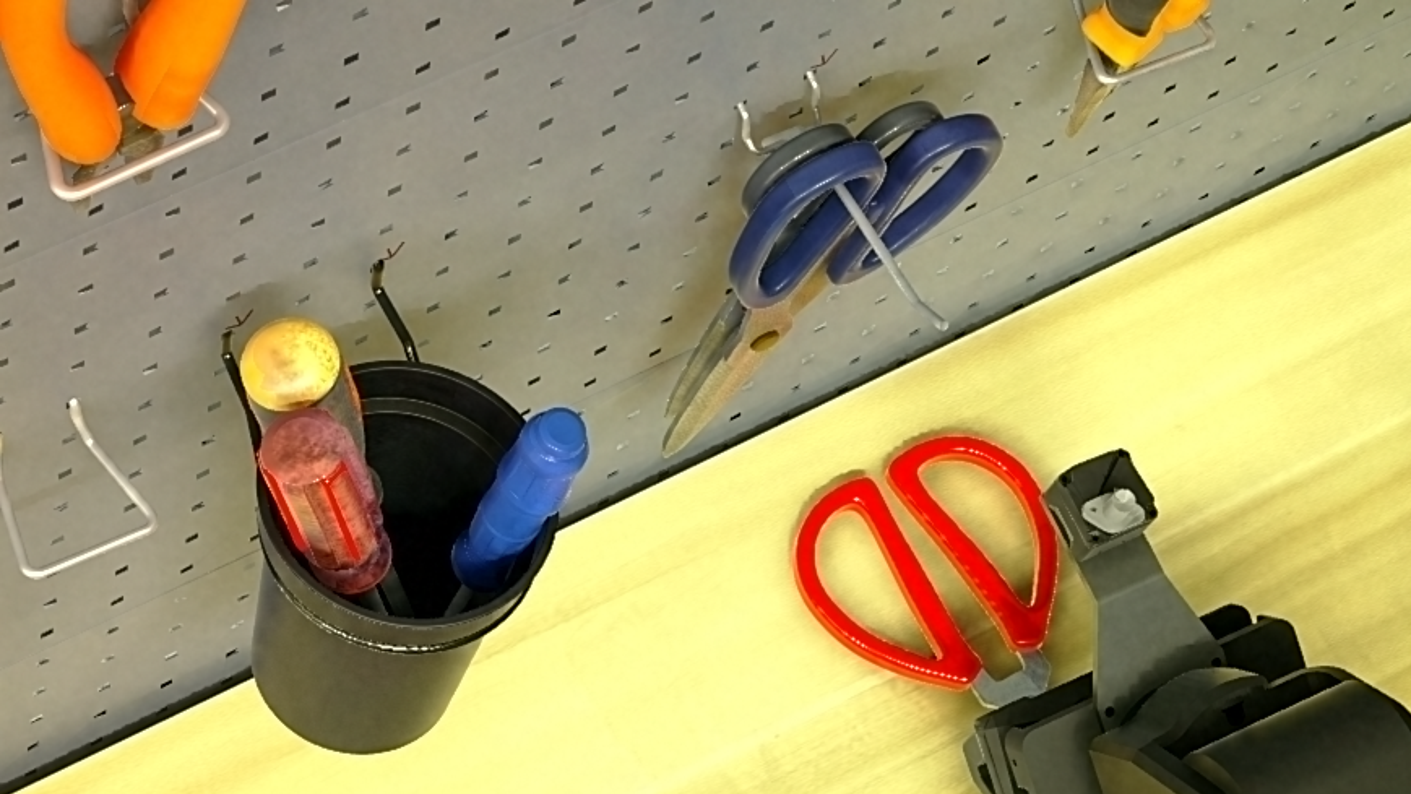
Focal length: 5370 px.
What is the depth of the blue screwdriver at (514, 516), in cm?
148.7
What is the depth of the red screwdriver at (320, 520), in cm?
154.2
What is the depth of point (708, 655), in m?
1.797
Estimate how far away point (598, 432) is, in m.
1.757
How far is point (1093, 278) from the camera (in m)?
1.876
